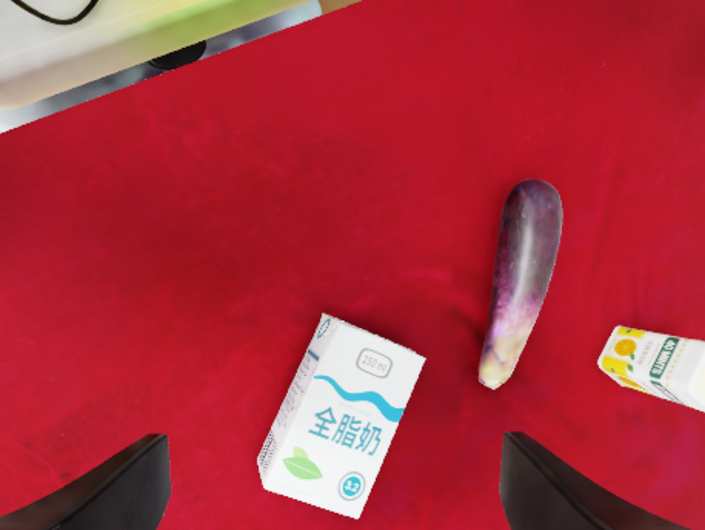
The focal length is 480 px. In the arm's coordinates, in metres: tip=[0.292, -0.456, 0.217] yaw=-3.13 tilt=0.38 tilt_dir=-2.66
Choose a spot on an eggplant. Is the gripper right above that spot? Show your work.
Eggplant: at (527, 273)
Where the gripper would land: (255, 348)
Offset right in the picture ~ 0.185 m
Offset up in the picture ~ 0.049 m
Picture right, in the arm's axes = (cos(yaw), sin(yaw)) = (cos(-3.13), sin(-3.13)) = (-1.000, -0.012)
Picture up, in the arm's axes = (-sin(yaw), cos(yaw)) = (0.012, -1.000)
Move = offset right * picture right + offset up * picture up = 0.185 * (-1.000, -0.012) + 0.049 * (0.012, -1.000) = (-0.184, -0.051) m
New position = tip + move = (0.292, -0.456) + (-0.184, -0.051) = (0.108, -0.507) m
Length of the move = sqrt((-0.184)**2 + (-0.051)**2) = 0.191 m
Lined up (within 0.02 m)? 0.191 >= 0.02, so no
